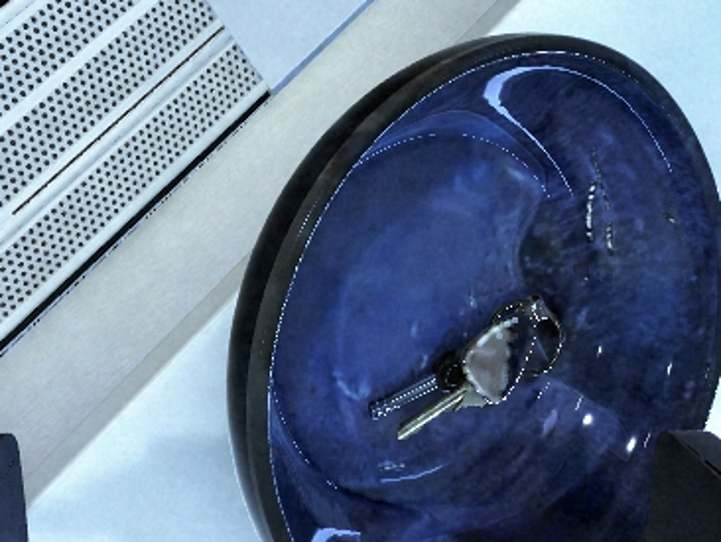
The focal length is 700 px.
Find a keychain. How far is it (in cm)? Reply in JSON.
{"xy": [511, 339], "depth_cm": 26.0}
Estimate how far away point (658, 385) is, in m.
0.261
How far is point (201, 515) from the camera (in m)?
0.235
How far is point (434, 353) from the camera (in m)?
0.260
